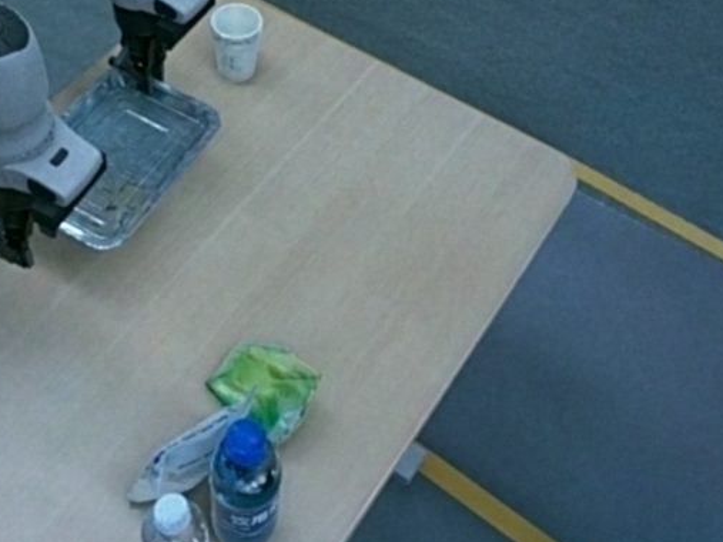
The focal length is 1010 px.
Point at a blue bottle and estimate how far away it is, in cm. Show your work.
Position in the image: (231, 522)
Edges: (211, 494), (279, 494)
Size in the image = 279 - 211 = 68 px
Physical size ≈ 6.6 cm
Depth = focal length × physical size / size in the image = 1010 × 6.6 / 68 = 98.0 cm
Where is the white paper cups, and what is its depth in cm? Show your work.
Position in the image: (241, 27)
Edges: (211, 22), (262, 22)
Size in the image = 262 - 211 = 51 px
Physical size ≈ 7.5 cm
Depth = focal length × physical size / size in the image = 1010 × 7.5 / 51 = 148.5 cm
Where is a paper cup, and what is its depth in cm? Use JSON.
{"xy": [243, 66], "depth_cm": 148.7}
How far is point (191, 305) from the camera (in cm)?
125.6
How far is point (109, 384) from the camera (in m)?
1.18
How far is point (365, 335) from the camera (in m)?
1.23
